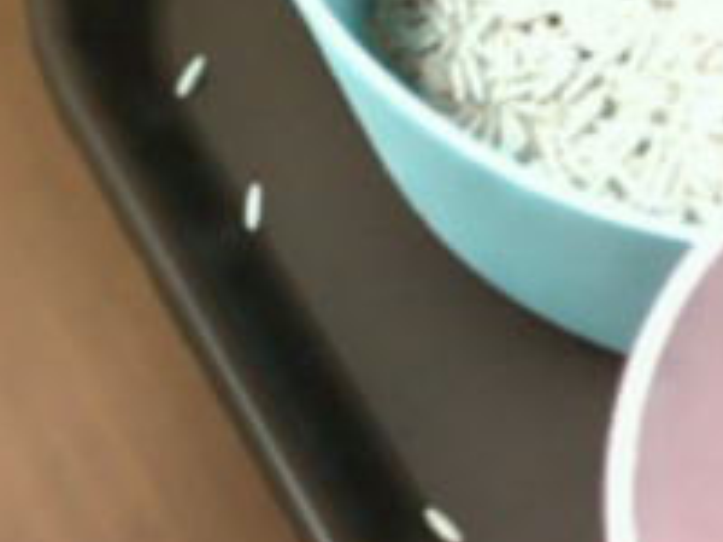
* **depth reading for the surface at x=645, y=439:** 7.4 inches
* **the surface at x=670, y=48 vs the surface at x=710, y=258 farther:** the surface at x=670, y=48
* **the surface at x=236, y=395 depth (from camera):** 10.5 inches
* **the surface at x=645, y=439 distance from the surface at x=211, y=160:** 4.8 inches
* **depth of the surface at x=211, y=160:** 11.9 inches
